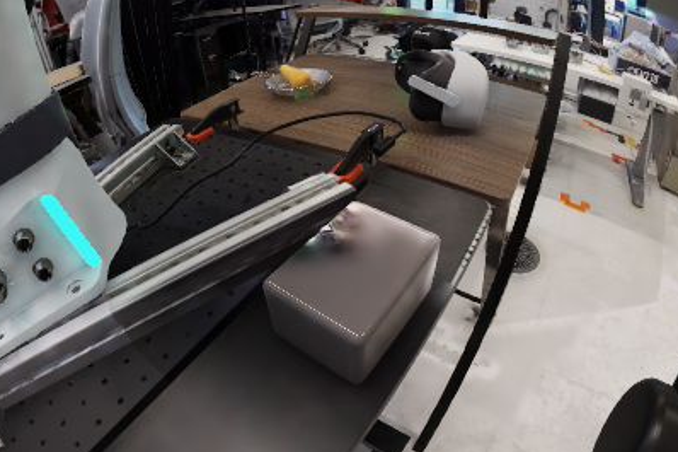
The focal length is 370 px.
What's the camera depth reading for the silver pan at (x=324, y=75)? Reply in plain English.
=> The camera is 28.3 inches from the silver pan at (x=324, y=75).
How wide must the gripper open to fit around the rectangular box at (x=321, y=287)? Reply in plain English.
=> Around 3.7 inches, I'd say.
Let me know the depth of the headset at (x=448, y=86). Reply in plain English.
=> 18.2 inches, roughly.
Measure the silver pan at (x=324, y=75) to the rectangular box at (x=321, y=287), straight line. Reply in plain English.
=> Somewhere around 24.0 inches.
